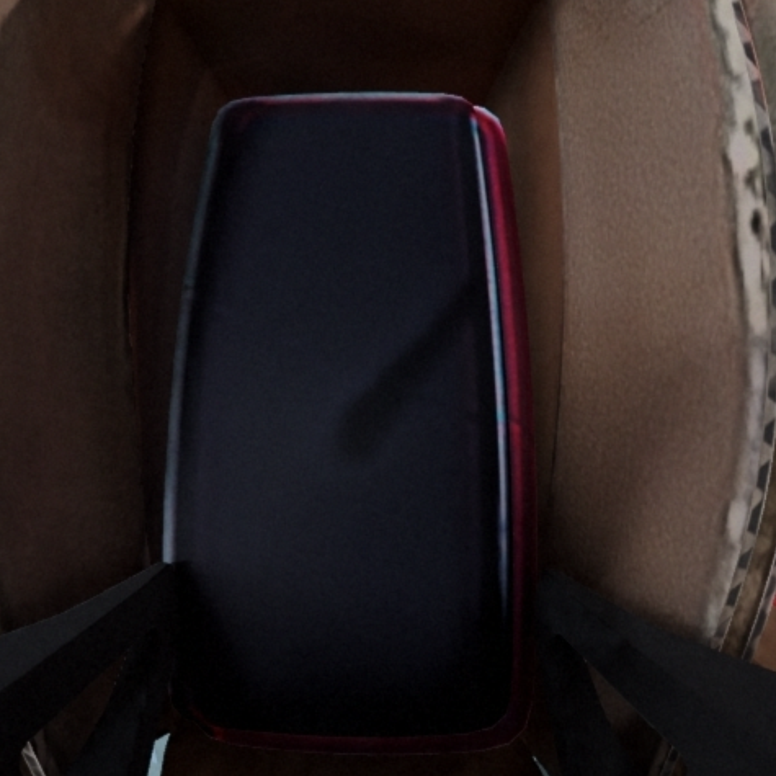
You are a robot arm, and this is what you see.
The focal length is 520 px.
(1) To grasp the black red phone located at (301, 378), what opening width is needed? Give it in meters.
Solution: 0.083 meters, roughly.
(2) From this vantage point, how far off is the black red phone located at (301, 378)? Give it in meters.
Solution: 0.115 meters or so.
